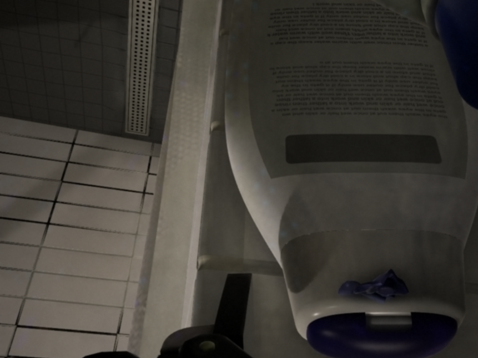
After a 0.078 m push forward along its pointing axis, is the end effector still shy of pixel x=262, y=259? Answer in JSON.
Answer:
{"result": false}
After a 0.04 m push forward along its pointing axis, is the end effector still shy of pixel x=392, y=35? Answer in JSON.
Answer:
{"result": true}
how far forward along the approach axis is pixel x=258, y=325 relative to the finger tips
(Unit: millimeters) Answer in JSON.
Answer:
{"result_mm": 15}
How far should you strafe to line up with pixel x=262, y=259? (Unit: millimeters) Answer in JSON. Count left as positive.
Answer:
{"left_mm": 38}
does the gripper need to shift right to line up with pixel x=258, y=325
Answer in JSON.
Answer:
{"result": false}
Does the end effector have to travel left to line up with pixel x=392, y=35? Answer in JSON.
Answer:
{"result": false}
